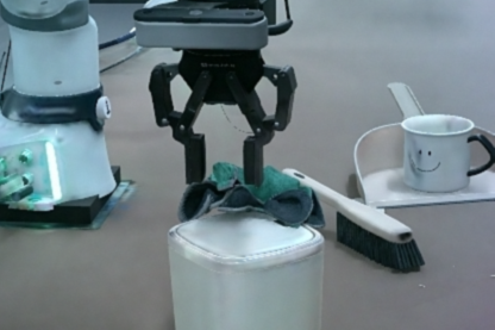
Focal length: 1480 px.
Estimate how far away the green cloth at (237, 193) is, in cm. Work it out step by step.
True span ≈ 14.1 cm
Opposite edges: (184, 191), (318, 198)
Apparent span = √((318 - 184)² + (198 - 191)²) = 134 px
Depth = focal length × true span / apparent span = 1480 × 14.1 / 134 = 155.7 cm
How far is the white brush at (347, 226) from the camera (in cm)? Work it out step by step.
True span ≈ 5.2 cm
Opposite edges: (340, 241), (360, 203)
Apparent span = √((360 - 340)² + (241 - 203)²) = 43 px
Depth = focal length × true span / apparent span = 1480 × 5.2 / 43 = 179.0 cm
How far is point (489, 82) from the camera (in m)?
2.518
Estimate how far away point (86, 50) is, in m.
1.866
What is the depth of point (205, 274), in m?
1.402
